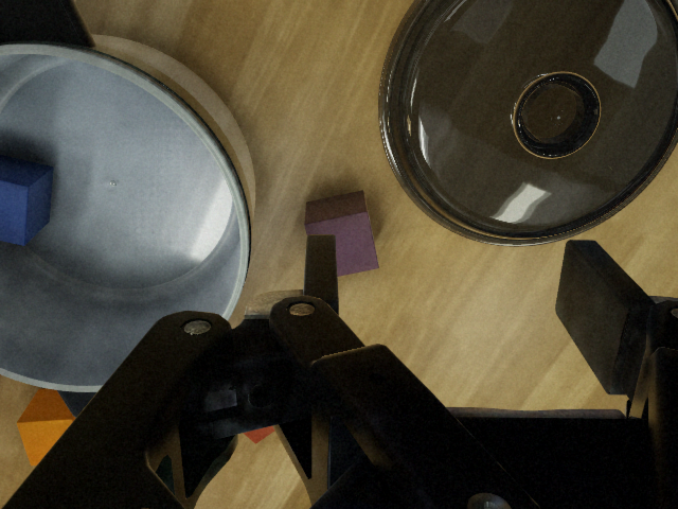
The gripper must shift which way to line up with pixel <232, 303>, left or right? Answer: Left.
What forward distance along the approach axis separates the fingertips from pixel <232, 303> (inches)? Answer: 1.7 in.
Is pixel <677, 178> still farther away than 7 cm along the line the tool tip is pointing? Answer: Yes.
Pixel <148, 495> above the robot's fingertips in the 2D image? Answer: No.
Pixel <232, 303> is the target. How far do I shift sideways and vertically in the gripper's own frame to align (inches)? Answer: 2.6 in left; 1.4 in down.
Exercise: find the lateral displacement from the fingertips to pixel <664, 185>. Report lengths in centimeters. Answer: 11.3 cm right.
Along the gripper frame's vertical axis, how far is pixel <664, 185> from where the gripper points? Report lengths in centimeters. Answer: 1.5 cm down.
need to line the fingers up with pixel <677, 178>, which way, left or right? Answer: Right.
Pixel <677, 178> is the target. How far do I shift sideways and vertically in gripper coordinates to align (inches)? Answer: 4.6 in right; 0.5 in down.
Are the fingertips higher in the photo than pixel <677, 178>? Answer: No.
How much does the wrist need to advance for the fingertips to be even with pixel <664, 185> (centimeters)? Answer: 10.8 cm.
